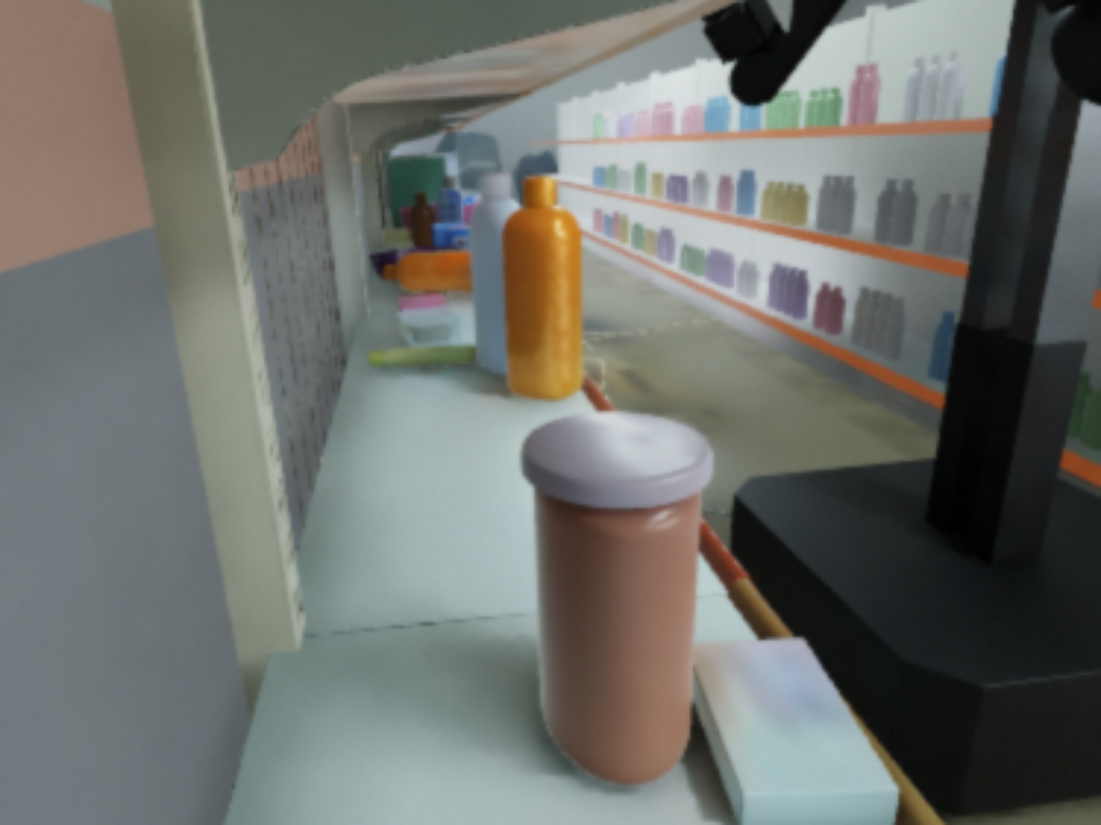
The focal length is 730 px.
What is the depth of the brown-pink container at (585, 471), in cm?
31.8
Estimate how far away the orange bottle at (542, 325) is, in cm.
77.2
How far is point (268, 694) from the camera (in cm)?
39.5
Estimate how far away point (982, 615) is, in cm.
101.4
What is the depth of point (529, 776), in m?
0.333
